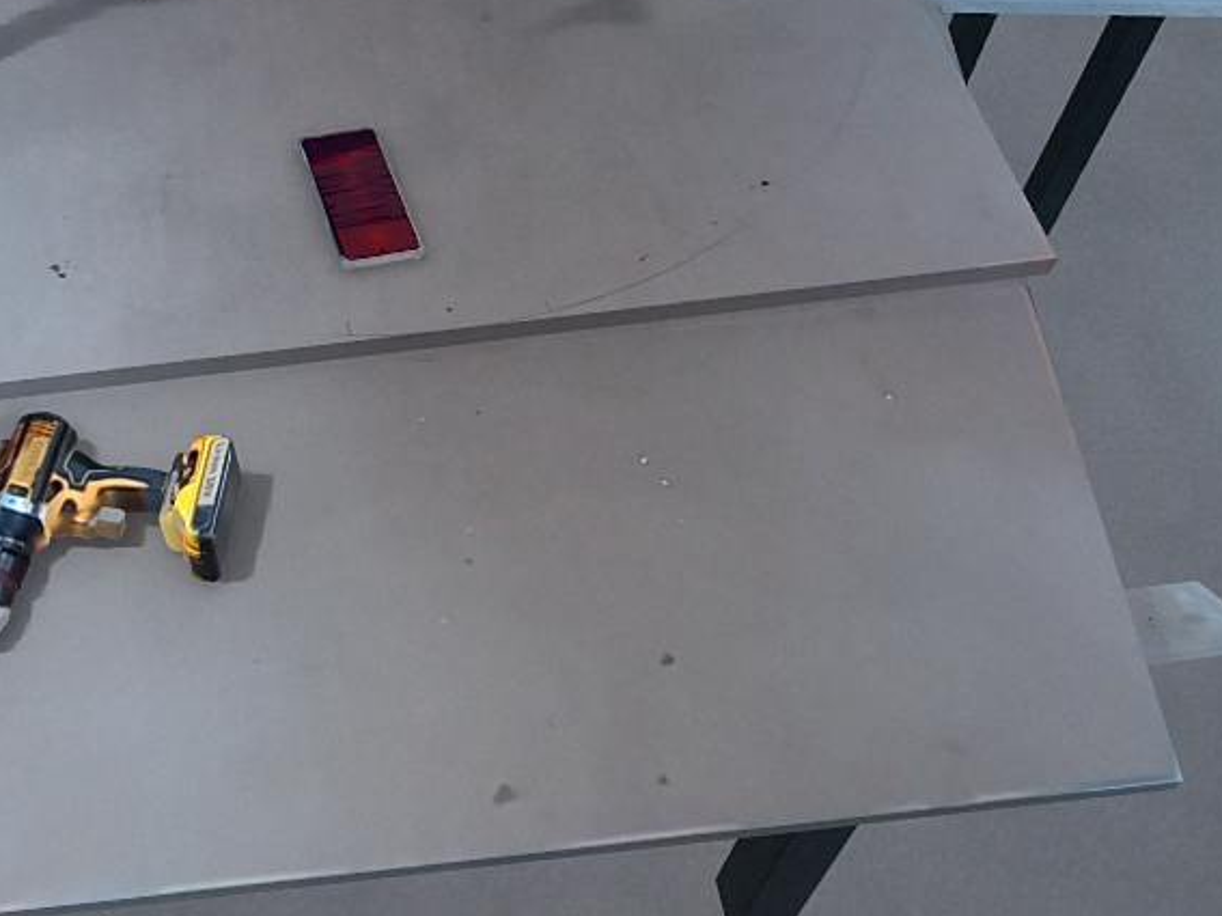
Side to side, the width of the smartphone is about 0.08 meters.
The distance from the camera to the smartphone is 1.91 meters.
